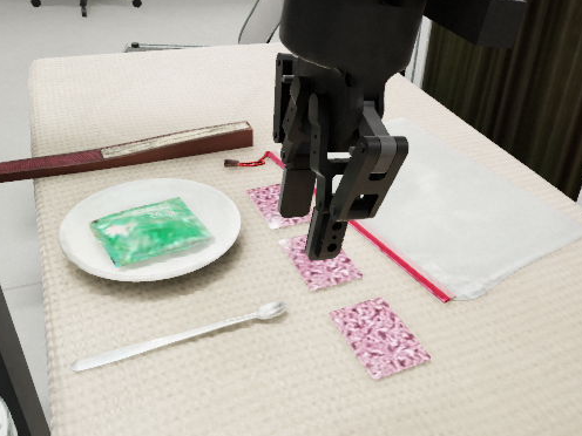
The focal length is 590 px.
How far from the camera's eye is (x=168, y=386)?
47.7 centimetres

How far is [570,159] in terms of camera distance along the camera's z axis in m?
0.983

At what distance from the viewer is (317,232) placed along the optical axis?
1.182 ft

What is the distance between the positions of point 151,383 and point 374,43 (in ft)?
1.067

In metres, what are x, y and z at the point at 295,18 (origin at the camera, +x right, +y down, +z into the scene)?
(0.002, -0.101, 0.300)

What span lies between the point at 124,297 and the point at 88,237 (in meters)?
0.096

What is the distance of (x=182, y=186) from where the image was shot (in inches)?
27.22

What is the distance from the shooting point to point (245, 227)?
0.656 metres

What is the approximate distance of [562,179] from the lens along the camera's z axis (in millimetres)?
1009

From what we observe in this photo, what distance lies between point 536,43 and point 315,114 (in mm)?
843

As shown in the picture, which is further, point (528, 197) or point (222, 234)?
point (528, 197)

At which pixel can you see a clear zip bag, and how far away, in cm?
(464, 219), 67.2 cm

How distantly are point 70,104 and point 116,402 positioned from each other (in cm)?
56.8

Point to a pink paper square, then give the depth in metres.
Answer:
(403, 352), 0.505 metres

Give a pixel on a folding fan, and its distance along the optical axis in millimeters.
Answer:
[212,142], 785 millimeters

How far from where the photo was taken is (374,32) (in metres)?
0.288

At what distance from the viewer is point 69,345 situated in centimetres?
51.3

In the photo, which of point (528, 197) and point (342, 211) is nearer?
point (342, 211)

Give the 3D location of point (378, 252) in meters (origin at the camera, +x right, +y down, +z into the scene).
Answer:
(0.093, 0.037, 0.624)

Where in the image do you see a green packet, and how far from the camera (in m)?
[139, 240], 0.598 m

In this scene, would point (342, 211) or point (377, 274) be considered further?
point (377, 274)

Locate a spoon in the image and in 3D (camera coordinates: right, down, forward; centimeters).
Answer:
(94,361), at (-15.8, 11.6, 49.5)
